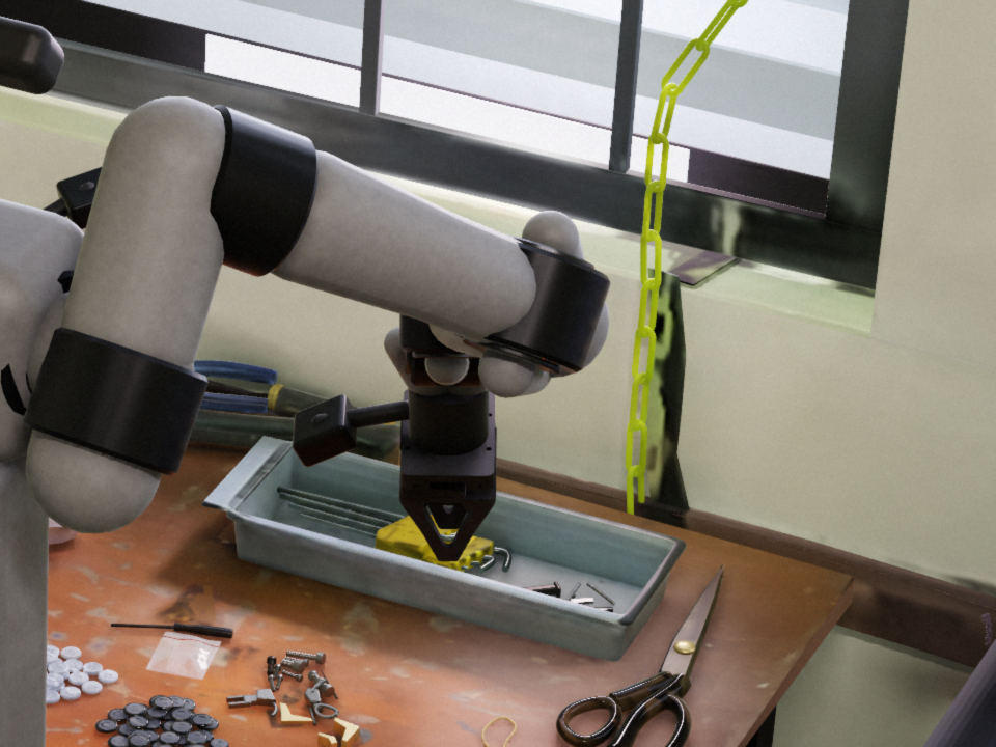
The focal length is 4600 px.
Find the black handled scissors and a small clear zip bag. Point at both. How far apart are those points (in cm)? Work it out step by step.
Black handled scissors: pixel (640, 697), depth ≈ 324.9 cm
Small clear zip bag: pixel (192, 663), depth ≈ 327.5 cm
Difference across the image ≈ 31.8 cm
Depth difference = 327.5 - 324.9 = 2.6 cm
Total distance = √(difference across the image² + depth difference²) = √(31.8² + 2.6²) = 31.9 cm
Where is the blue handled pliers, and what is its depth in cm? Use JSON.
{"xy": [259, 377], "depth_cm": 358.3}
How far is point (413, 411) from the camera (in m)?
3.221
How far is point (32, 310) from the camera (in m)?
2.685
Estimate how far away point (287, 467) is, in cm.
346.6
